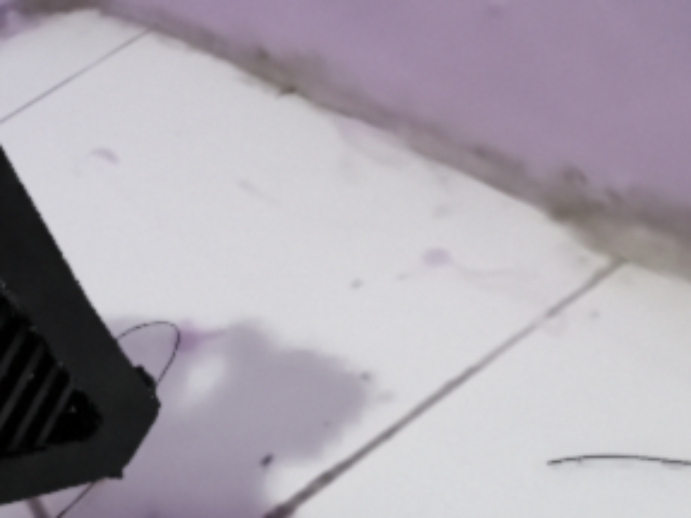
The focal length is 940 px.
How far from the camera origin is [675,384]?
35.4 centimetres

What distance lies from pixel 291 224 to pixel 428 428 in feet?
0.495

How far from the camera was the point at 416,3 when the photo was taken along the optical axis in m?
0.436

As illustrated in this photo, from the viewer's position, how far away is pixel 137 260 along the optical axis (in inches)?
19.07

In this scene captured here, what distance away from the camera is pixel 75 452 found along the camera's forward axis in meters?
0.152

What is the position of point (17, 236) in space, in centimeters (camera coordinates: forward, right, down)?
(11.9, -4.3, -0.3)

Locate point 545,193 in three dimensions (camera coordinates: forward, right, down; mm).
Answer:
(437, 87, -28)

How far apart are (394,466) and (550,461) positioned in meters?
0.056

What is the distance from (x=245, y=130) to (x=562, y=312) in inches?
9.21

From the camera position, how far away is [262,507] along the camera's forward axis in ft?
1.154

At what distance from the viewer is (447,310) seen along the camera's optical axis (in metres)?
0.407

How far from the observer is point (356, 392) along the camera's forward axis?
38.4 cm

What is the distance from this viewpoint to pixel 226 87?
59.0cm

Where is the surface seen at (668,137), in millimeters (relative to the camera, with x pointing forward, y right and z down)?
(361, 114, -42)

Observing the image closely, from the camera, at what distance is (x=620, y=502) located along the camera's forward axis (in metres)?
0.323
